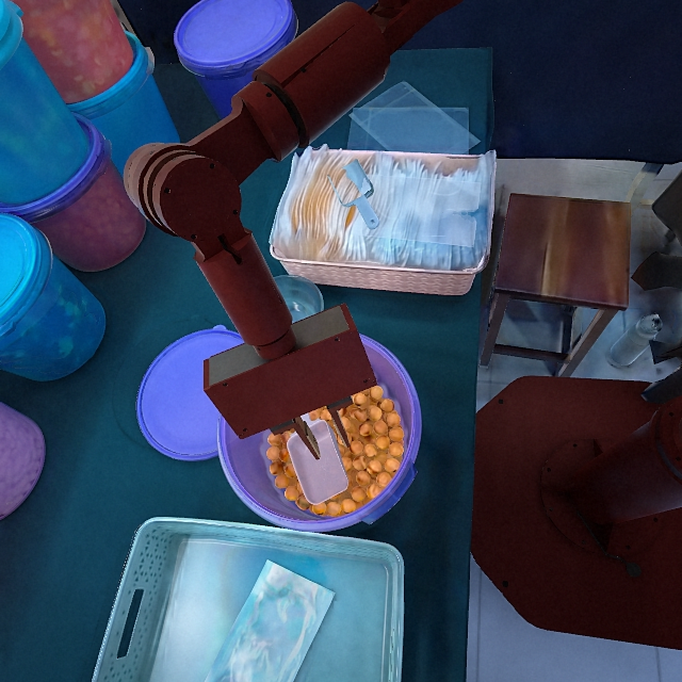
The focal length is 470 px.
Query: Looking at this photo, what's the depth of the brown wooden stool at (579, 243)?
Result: Around 108.0 centimetres
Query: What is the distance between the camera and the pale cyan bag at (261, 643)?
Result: Around 55.2 centimetres
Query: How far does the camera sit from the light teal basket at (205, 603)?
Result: Around 58.4 centimetres
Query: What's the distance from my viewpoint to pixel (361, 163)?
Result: Around 75.7 centimetres
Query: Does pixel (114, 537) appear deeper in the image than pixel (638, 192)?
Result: No
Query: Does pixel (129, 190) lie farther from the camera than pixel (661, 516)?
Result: No
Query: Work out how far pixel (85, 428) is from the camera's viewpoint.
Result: Around 72.0 centimetres
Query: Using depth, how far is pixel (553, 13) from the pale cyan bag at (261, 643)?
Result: Around 114.5 centimetres
